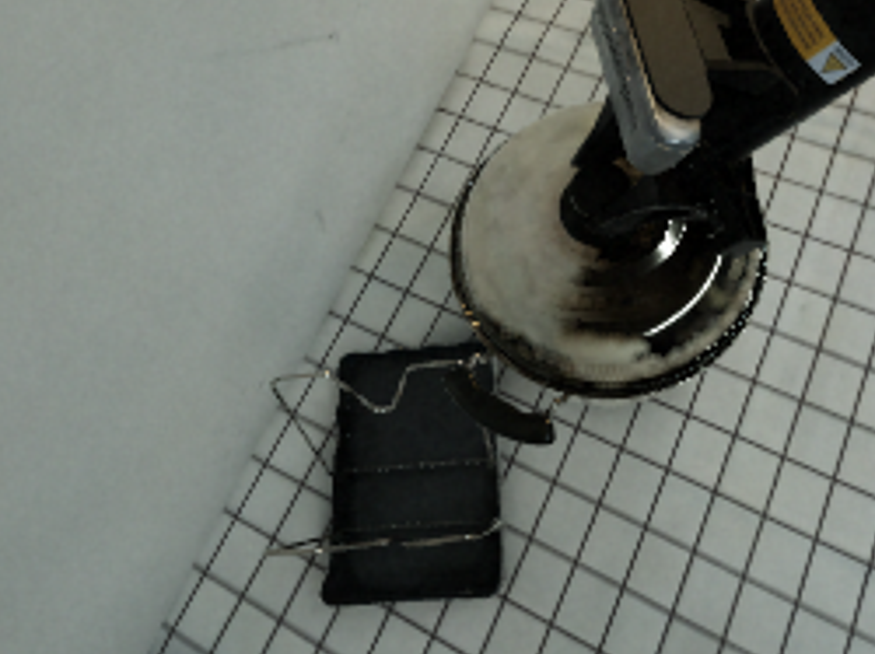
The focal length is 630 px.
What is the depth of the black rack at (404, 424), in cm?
50.7
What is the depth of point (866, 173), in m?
0.573
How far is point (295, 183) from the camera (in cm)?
48.7
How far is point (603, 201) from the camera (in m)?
0.367
